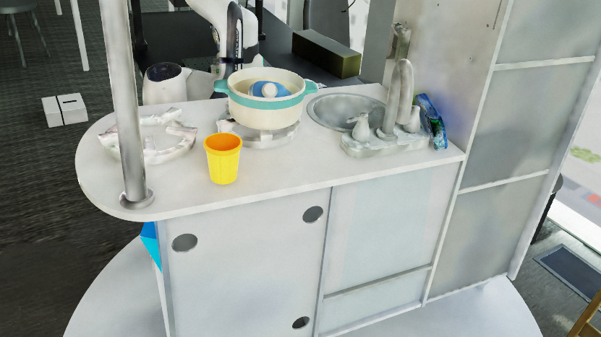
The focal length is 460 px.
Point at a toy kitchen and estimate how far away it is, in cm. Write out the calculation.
Position in the image: (346, 237)
Opposite edges: (83, 135), (575, 135)
Apparent size = 575 - 83 = 492 px
Actual size ~ 85.6 cm
Depth = focal length * actual size / apparent size = 460 * 85.6 / 492 = 80.0 cm
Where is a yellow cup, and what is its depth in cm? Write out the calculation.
Position in the image: (222, 165)
Opposite edges: (222, 132), (222, 184)
Apparent size = 184 - 132 = 52 px
Actual size ~ 7.2 cm
Depth = focal length * actual size / apparent size = 460 * 7.2 / 52 = 63.7 cm
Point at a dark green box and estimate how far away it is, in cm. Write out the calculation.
Position in the image: (308, 47)
Opposite edges: (318, 67), (333, 39)
Apparent size = sqrt((333 - 318)**2 + (67 - 39)**2) = 32 px
Actual size ~ 13.2 cm
Depth = focal length * actual size / apparent size = 460 * 13.2 / 32 = 189.8 cm
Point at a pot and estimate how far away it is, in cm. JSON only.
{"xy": [257, 107], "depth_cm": 69.2}
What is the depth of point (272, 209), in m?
0.661
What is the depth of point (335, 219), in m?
0.730
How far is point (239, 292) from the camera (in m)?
0.720
